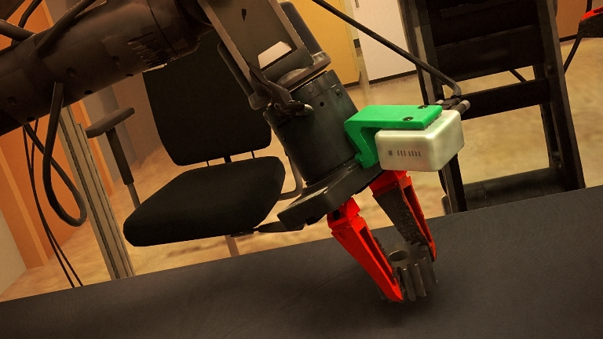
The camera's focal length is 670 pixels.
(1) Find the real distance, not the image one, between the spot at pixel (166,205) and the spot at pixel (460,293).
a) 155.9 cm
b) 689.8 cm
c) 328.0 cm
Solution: a
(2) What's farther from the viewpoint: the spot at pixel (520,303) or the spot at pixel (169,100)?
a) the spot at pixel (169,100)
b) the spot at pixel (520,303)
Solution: a
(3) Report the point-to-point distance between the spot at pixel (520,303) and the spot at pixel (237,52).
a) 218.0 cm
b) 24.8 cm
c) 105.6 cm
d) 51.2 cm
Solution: b
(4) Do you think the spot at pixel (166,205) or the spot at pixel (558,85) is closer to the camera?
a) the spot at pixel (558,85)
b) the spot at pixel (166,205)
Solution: a
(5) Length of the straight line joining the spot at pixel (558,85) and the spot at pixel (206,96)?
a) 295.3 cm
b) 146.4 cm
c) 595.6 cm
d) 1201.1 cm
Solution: b
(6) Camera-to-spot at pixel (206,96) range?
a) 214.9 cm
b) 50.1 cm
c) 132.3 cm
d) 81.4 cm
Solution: a
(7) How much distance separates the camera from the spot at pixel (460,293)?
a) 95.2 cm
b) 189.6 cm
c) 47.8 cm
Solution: c
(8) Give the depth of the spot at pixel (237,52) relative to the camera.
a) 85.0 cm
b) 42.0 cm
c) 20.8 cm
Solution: b
